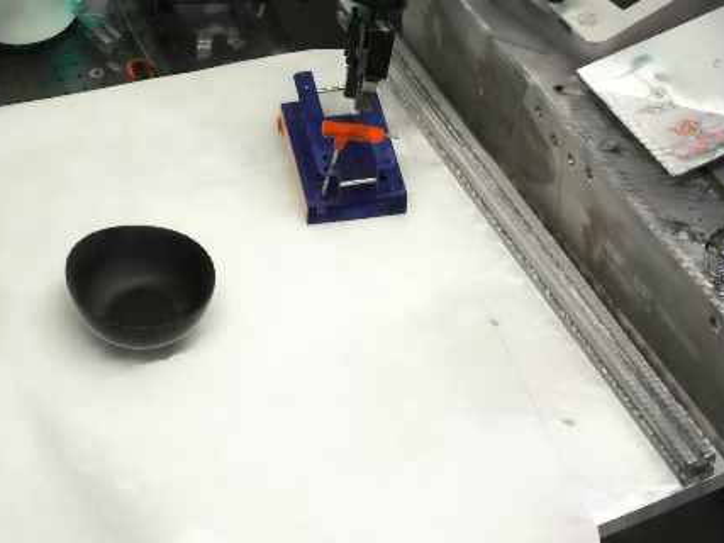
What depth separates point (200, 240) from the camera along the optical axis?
3.426 meters

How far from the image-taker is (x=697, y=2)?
11.217ft

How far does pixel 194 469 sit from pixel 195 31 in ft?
2.808

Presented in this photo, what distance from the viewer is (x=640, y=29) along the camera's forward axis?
3.363 metres

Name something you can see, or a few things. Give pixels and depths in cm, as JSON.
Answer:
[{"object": "black bowl", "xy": [114, 277], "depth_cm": 335.5}, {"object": "orange hex key", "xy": [362, 133], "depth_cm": 335.0}, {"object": "paper sheet", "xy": [679, 100], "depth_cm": 328.5}]

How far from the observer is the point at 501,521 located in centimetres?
311.8

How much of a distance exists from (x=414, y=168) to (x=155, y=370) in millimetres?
459

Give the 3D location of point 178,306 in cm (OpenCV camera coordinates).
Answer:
(-21.3, 4.0, 333.9)

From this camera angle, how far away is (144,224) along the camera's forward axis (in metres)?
3.443

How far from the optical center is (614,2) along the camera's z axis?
337.3 cm

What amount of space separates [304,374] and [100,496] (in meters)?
0.289

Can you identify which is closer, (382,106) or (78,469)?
(78,469)

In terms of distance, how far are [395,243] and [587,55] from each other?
32.3 centimetres

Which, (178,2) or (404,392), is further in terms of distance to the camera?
(178,2)

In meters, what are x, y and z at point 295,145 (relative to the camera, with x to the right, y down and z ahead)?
(-0.081, -0.154, 3.502)

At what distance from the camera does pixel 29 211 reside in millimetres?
3456

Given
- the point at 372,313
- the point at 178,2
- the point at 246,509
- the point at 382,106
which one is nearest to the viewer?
the point at 246,509

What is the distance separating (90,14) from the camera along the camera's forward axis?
12.378 ft
